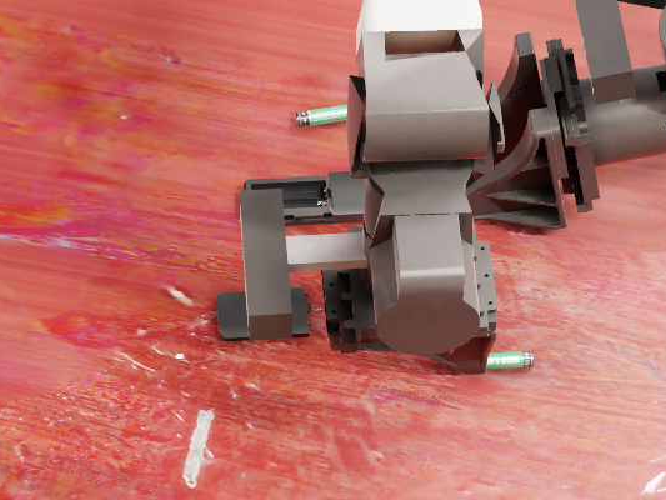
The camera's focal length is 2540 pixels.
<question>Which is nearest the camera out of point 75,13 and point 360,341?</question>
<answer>point 360,341</answer>
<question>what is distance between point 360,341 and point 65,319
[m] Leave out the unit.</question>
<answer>0.2</answer>
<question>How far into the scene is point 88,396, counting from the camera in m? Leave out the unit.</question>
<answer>1.6</answer>
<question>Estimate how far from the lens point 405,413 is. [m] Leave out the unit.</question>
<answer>1.6</answer>
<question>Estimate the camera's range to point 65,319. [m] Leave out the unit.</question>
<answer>1.6</answer>
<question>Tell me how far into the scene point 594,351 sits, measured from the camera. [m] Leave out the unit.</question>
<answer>1.6</answer>
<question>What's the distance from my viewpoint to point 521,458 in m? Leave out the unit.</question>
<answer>1.5</answer>
